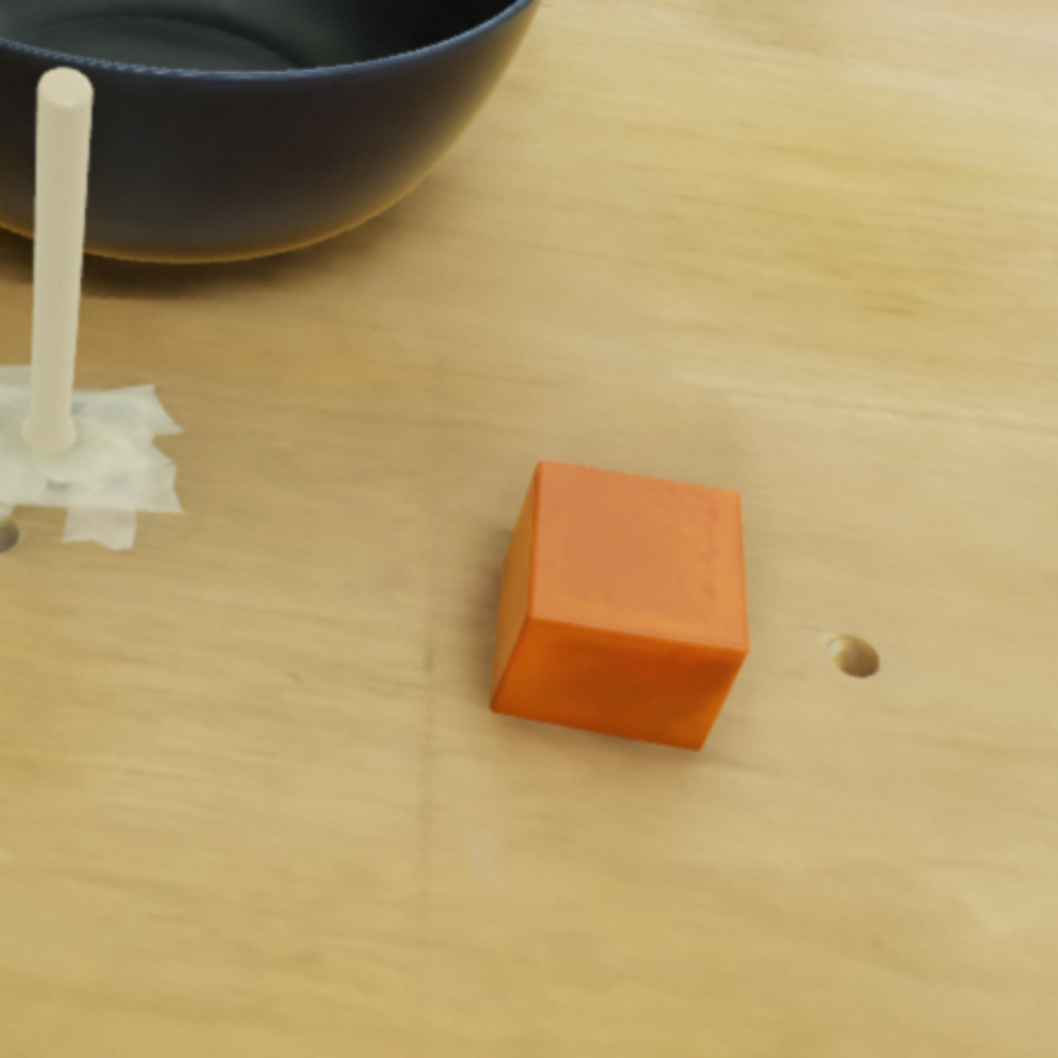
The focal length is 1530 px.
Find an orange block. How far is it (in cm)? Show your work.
Position in the image: (605, 638)
Edges: (605, 733), (647, 476)
Size in the image = sqrt((647 - 605)**2 + (733 - 476)**2) = 260 px
True size ~ 4.5 cm
Distance from the camera = focal length * true size / size in the image = 1530 * 4.5 / 260 = 26.5 cm
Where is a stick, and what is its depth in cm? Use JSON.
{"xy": [52, 186], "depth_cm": 21.7}
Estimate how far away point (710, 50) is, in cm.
43.4
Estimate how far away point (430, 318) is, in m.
0.332
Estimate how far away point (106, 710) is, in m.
0.250
